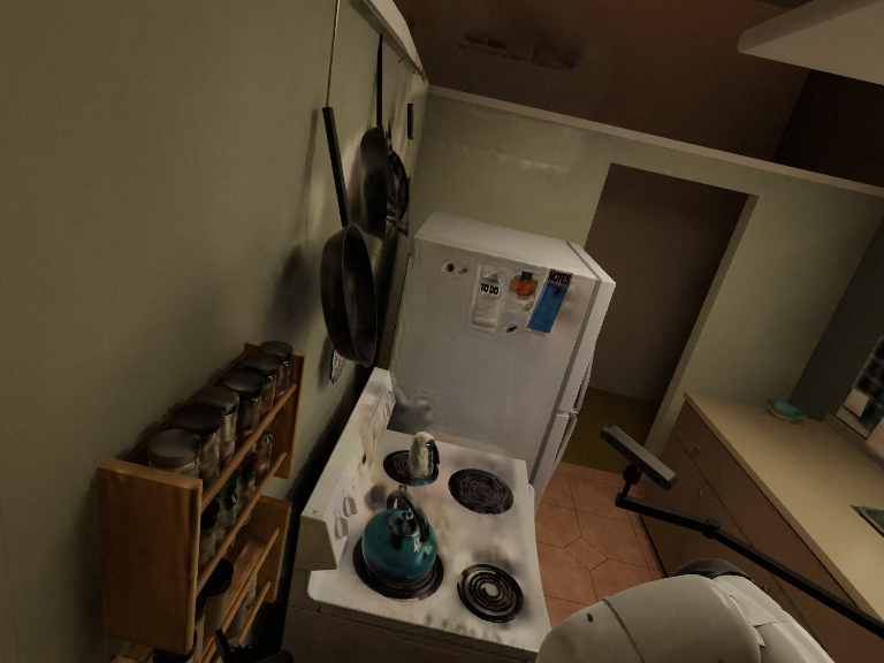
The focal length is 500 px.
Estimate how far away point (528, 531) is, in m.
1.552
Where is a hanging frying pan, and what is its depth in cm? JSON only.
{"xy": [352, 296], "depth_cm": 105.7}
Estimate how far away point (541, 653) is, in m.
0.464
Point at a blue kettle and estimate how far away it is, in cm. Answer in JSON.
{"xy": [412, 563], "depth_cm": 123.3}
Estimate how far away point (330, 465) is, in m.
1.266
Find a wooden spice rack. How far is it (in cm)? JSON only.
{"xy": [146, 534], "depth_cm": 49.6}
